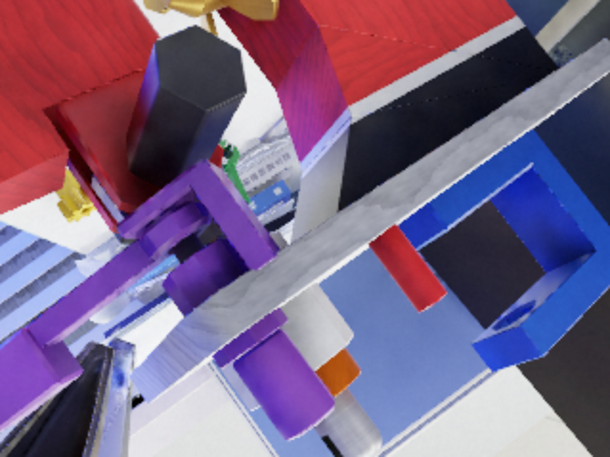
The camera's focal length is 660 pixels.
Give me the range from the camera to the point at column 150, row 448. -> 114.0cm
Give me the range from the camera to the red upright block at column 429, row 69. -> 22.4cm
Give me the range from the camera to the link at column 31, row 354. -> 15.1cm
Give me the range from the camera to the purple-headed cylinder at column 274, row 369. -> 14.5cm
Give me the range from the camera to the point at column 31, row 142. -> 16.4cm
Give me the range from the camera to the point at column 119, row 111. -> 17.7cm
